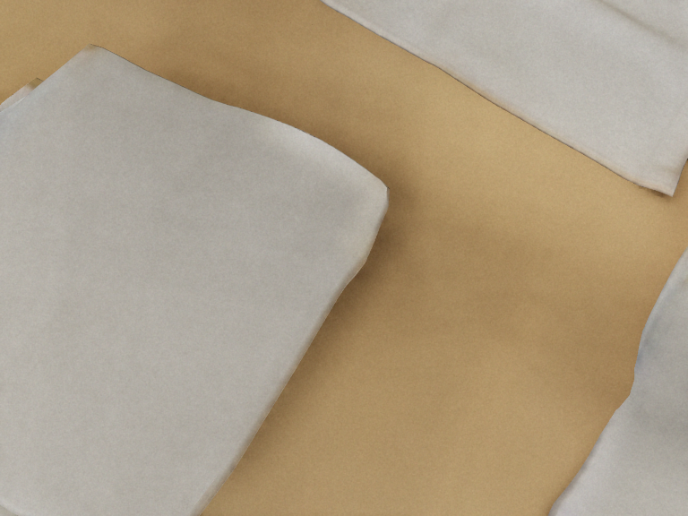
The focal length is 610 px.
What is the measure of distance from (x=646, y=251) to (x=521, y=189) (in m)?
0.070

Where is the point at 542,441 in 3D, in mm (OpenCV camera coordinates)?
(85, 79, 261)

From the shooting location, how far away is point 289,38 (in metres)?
0.349

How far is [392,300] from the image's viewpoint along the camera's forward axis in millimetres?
282

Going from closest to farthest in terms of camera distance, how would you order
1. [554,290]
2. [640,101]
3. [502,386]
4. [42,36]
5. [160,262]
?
[160,262], [502,386], [554,290], [42,36], [640,101]

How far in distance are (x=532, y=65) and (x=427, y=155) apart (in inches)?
3.79

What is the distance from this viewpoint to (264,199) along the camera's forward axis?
0.231 metres

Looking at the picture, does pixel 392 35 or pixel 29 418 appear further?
pixel 392 35

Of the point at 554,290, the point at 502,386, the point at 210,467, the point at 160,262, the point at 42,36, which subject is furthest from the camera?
the point at 42,36

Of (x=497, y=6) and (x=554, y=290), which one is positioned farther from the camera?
(x=497, y=6)

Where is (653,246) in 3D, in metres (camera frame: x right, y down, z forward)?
(0.160, -0.006, 0.314)

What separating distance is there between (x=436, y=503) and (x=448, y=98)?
21.5cm

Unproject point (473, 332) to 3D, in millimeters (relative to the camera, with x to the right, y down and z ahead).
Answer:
(60, 34, 280)

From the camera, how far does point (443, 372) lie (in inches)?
10.60

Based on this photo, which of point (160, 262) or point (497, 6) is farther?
point (497, 6)

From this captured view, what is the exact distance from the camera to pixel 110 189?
0.759ft

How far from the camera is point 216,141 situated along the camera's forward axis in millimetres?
243

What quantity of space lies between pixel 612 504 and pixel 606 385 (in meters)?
0.053

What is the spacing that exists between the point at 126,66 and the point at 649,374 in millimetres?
271

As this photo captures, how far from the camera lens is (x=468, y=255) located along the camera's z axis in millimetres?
298

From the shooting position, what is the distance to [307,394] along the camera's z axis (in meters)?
0.257

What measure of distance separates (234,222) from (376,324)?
8.6 centimetres

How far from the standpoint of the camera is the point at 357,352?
0.881 feet
